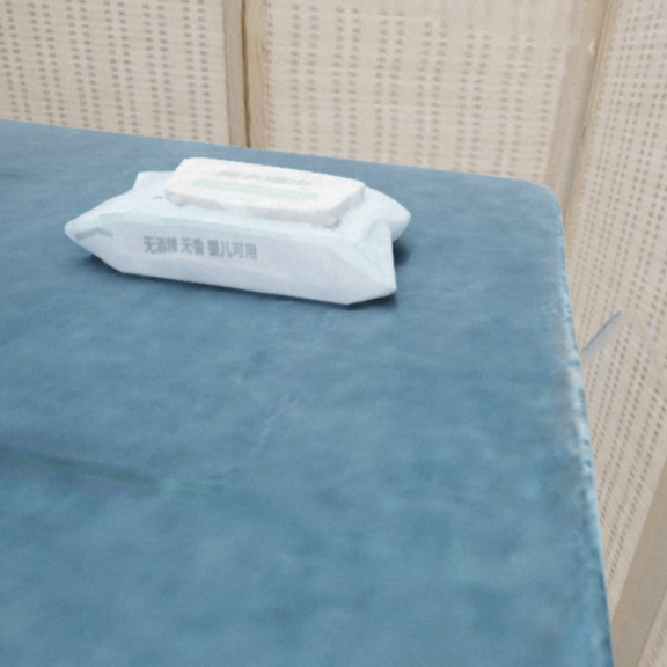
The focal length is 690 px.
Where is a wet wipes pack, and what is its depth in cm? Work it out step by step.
Pixel: (197, 213)
Edges: (99, 205), (392, 247)
Size in the image = √((392 - 99)² + (247 - 205)²) = 296 px
True size ≈ 18.0 cm
Depth = focal length × true size / size in the image = 690 × 18.0 / 296 = 42.0 cm
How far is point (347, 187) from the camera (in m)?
0.434
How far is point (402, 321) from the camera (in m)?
0.383
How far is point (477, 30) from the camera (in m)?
0.951
